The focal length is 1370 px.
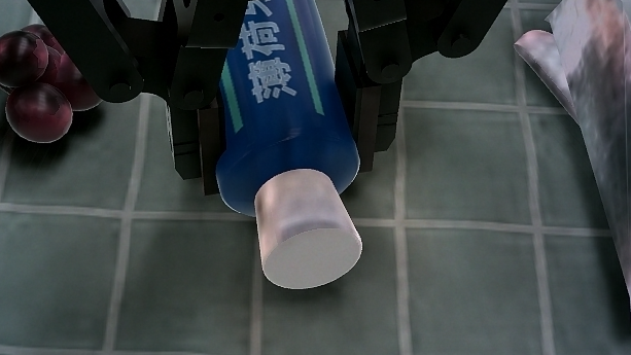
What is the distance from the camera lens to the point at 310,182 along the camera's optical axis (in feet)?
1.16

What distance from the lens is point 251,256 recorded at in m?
0.38

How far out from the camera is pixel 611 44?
1.266 ft

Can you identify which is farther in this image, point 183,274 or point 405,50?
point 183,274

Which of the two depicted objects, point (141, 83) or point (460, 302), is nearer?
point (141, 83)

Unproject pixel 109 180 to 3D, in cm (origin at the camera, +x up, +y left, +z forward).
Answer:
(-0.1, 5.9, 39.4)

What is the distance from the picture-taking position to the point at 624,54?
0.38 m

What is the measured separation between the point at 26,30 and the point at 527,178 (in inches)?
6.07

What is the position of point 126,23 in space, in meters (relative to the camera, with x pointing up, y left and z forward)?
(0.038, 0.047, 0.342)

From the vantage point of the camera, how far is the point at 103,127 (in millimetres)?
407

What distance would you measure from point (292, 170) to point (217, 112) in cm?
2.5

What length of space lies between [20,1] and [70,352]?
0.447ft

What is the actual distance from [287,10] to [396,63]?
5.8 centimetres

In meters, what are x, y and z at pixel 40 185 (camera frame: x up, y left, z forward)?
(-0.002, 0.079, 0.392)

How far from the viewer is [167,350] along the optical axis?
358 millimetres

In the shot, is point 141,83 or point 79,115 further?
point 79,115

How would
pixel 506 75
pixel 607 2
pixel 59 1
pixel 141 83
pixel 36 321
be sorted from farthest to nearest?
pixel 506 75 > pixel 607 2 > pixel 36 321 > pixel 141 83 > pixel 59 1

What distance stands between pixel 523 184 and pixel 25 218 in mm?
143

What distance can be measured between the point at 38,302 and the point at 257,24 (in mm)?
98

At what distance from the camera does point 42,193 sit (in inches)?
15.36

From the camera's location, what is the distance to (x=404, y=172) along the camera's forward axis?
40.0 cm

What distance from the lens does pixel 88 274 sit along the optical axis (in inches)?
14.67

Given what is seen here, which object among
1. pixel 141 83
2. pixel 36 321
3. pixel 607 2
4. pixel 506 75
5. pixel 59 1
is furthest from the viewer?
pixel 506 75
